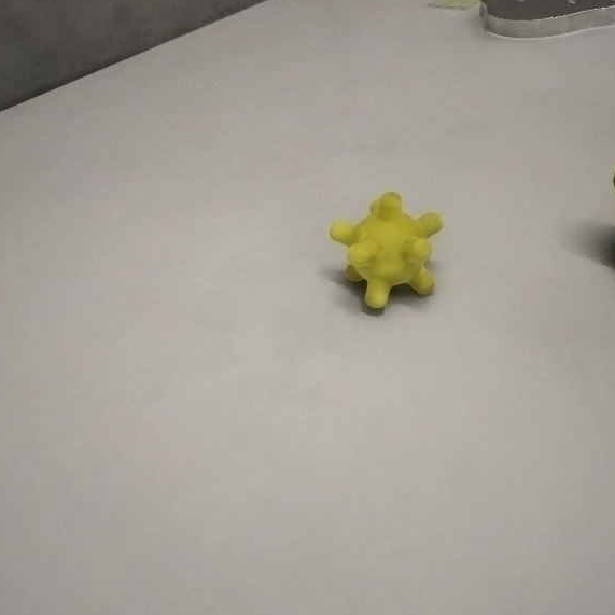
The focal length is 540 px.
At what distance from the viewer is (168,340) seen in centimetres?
37.2

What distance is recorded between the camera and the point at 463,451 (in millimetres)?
267

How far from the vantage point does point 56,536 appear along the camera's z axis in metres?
0.276

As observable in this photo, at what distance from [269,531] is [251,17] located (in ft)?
3.305

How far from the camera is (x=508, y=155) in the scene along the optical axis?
46.4cm

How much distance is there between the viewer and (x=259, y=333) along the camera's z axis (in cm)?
36.0

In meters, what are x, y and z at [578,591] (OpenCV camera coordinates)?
(0.107, 0.112, 0.214)

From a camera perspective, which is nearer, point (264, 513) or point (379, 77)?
point (264, 513)

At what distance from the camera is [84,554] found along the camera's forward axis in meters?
0.266

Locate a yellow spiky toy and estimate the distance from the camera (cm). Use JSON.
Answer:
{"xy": [390, 263], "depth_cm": 33.0}

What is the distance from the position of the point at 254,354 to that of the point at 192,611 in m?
0.151

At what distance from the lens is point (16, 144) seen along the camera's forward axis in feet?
2.439

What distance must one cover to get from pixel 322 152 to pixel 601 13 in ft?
1.263

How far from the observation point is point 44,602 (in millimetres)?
251

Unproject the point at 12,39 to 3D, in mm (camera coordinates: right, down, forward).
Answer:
(-477, -433, 855)

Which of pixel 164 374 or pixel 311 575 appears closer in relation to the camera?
pixel 311 575

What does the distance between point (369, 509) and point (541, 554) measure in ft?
0.243

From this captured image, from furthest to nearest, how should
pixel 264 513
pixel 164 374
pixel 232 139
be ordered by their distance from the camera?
1. pixel 232 139
2. pixel 164 374
3. pixel 264 513
